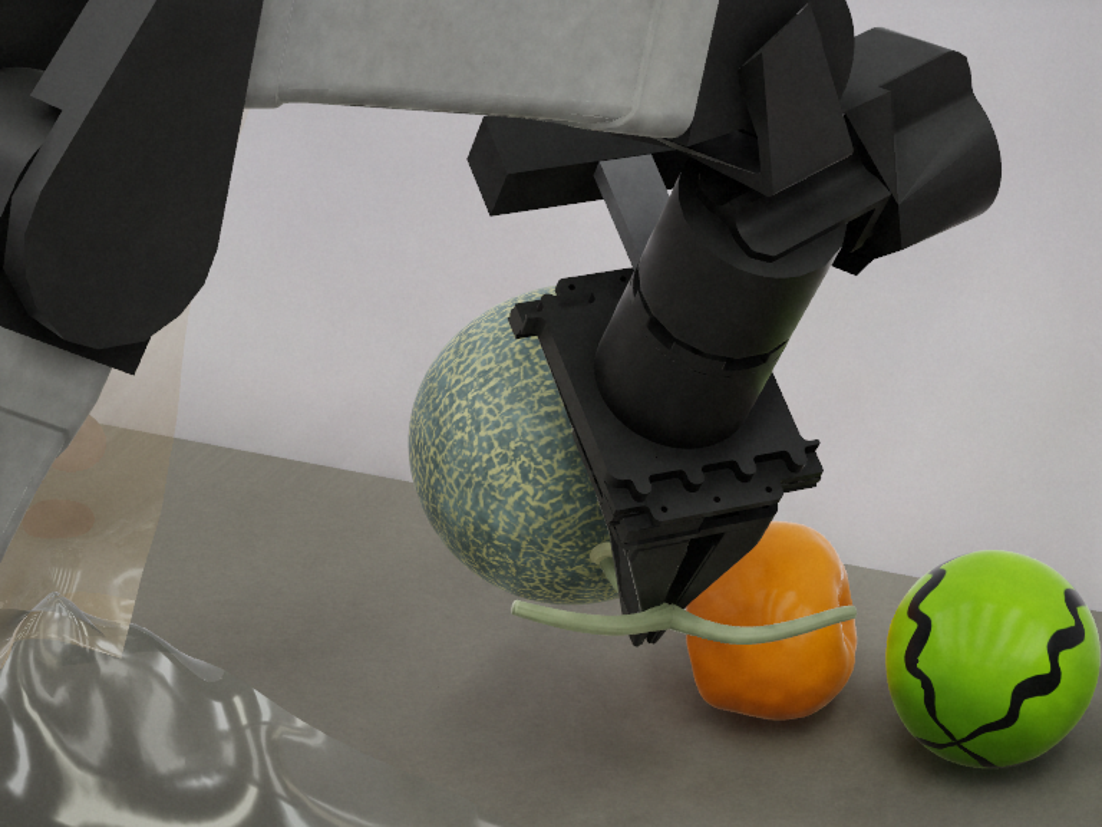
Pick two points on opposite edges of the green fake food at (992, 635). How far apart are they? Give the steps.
Physical span ~ 8.5 cm
Endpoints: (992, 550), (992, 768)
Span in the image = 768 - 550 = 218 px
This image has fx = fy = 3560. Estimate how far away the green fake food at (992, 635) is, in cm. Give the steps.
Depth = focal length * physical span / span in the image = 3560 * 8.5 / 218 = 138.8 cm
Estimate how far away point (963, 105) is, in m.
1.183
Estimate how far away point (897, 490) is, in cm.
156.2
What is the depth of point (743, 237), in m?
1.130
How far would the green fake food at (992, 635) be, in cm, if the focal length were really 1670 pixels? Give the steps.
Depth = focal length * physical span / span in the image = 1670 * 8.5 / 218 = 65.1 cm
